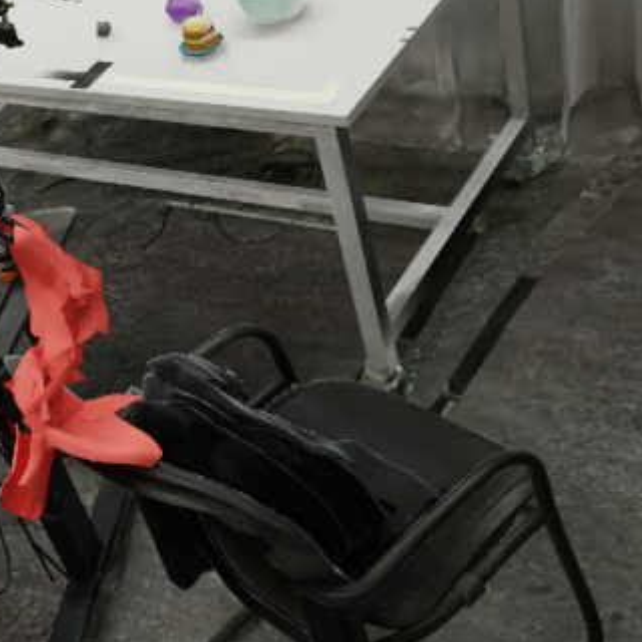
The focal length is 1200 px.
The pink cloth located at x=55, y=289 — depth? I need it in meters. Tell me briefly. About 1.41 meters.
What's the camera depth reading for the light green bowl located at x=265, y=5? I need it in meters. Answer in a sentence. The light green bowl located at x=265, y=5 sits about 2.43 meters away.
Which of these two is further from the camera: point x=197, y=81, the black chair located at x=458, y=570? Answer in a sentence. I'd go with point x=197, y=81.
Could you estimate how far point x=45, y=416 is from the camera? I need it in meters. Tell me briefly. Roughly 1.36 meters.
